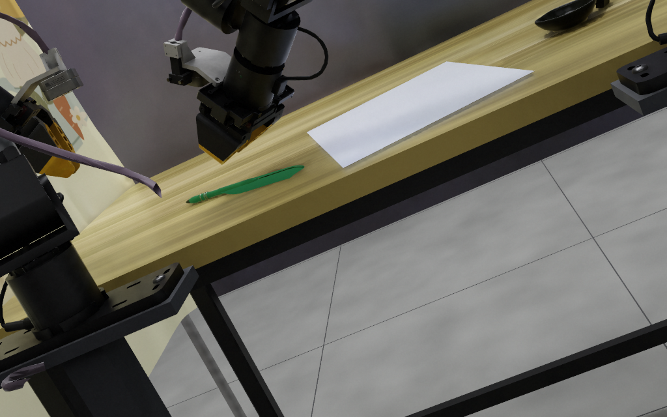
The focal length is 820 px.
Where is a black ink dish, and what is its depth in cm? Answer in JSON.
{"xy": [568, 20], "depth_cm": 93.1}
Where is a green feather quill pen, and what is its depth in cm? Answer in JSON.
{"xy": [243, 185], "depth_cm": 95.6}
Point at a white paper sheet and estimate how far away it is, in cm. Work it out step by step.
Position in the image: (432, 94)
Edges: (325, 150), (490, 66)
Span in the image = √((490 − 325)² + (150 − 66)²) = 185 px
Actual span ≈ 21.3 cm
Distance = focal length × actual span / span in the image = 820 × 21.3 / 185 = 94.4 cm
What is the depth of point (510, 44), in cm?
102.6
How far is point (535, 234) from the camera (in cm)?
238.0
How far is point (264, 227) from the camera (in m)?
0.808
